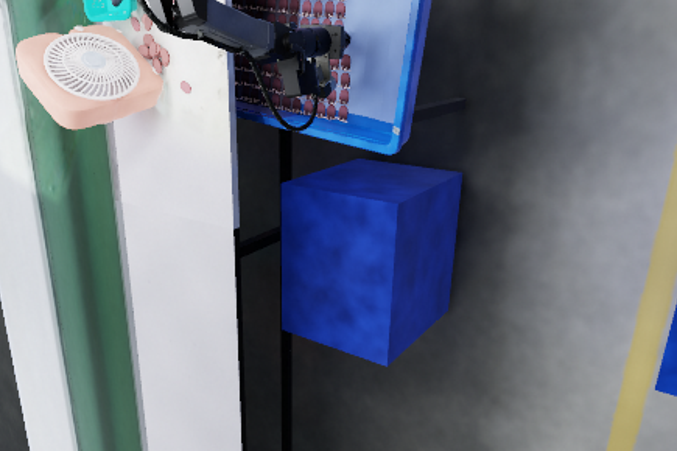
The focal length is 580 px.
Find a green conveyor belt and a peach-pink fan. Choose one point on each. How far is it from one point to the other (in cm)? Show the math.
Green conveyor belt: at (109, 411), depth ≈ 196.3 cm
Peach-pink fan: at (97, 92), depth ≈ 126.5 cm
Offset in the image plane ≈ 90.2 cm
Depth offset = 196.3 - 126.5 = 69.8 cm
Straight-line distance = sqrt(offset in the image plane^2 + depth offset^2) = sqrt(90.2^2 + 69.8^2) = 114.1 cm
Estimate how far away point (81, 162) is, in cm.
165.1
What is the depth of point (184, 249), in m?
1.494
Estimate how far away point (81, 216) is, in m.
1.730
